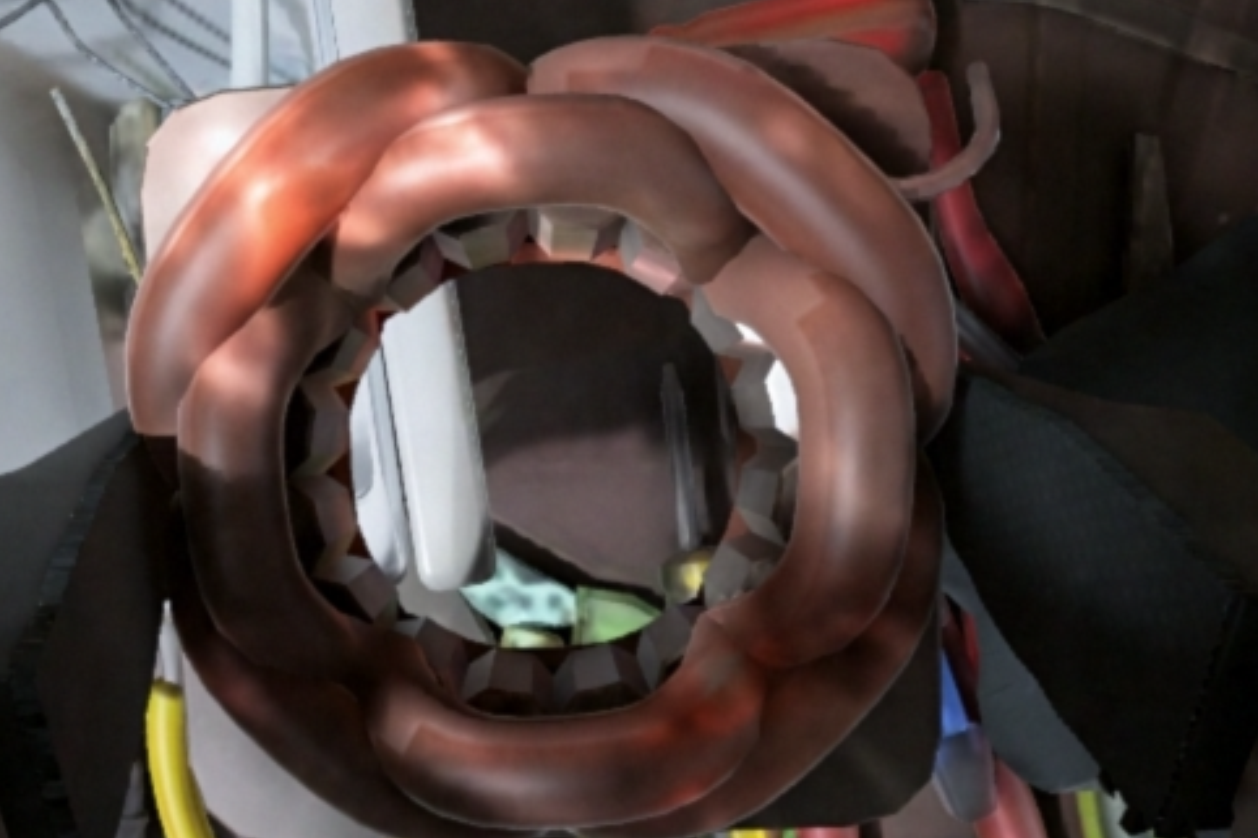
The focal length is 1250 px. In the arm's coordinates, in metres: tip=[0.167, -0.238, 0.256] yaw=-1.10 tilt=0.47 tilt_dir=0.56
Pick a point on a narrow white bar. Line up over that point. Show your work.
Narrow white bar: pixel (254, 35)
Spot straight below the gripper: (497, 424)
Offset right in the picture: about -0.042 m
Offset up in the picture: about 0.073 m
Picture right, in the arm's axes = (cos(yaw), sin(yaw)) = (cos(-1.10), sin(-1.10)) = (0.454, -0.891)
Picture up, in the arm's axes = (-sin(yaw), cos(yaw)) = (0.891, 0.454)
Move = offset right * picture right + offset up * picture up = -0.042 * (0.454, -0.891) + 0.073 * (0.891, 0.454) = (0.046, 0.071) m
New position = tip + move = (0.167, -0.238) + (0.046, 0.071) = (0.213, -0.167) m
Length of the move = sqrt(0.046^2 + 0.071^2) = 0.085 m
Lined up before the move (within 0.02 m)? 0.085 >= 0.02, so no
